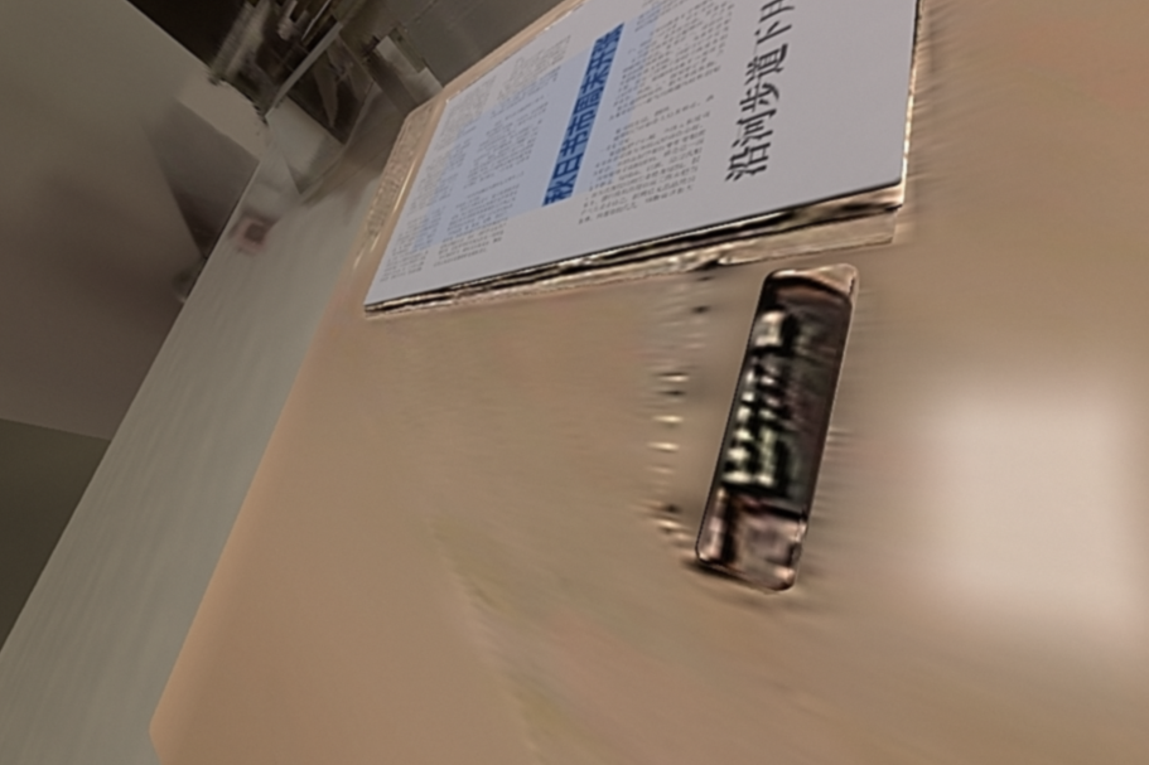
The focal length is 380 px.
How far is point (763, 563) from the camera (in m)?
0.08
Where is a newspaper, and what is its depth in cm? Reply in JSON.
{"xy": [548, 190], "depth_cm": 18.1}
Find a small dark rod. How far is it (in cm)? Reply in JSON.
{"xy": [782, 390], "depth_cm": 9.1}
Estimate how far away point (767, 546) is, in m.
0.08
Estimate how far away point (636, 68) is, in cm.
17.4
